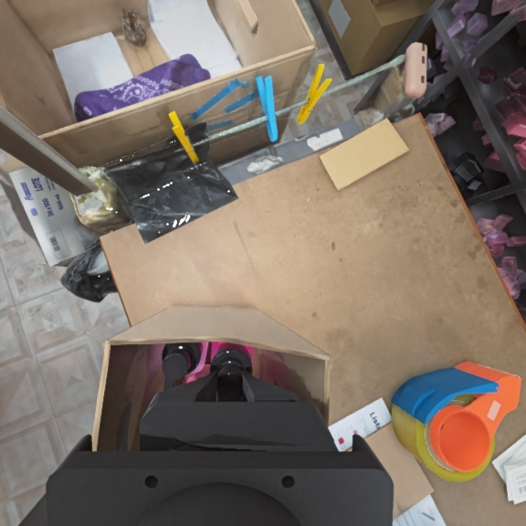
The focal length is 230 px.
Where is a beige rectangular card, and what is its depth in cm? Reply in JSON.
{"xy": [341, 172], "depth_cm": 38.0}
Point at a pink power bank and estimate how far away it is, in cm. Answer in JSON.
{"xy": [419, 66], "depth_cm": 35.9}
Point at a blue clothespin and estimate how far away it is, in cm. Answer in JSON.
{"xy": [268, 108], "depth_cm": 33.8}
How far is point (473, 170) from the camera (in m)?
1.25
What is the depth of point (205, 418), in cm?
8.8
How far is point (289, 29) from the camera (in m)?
0.35
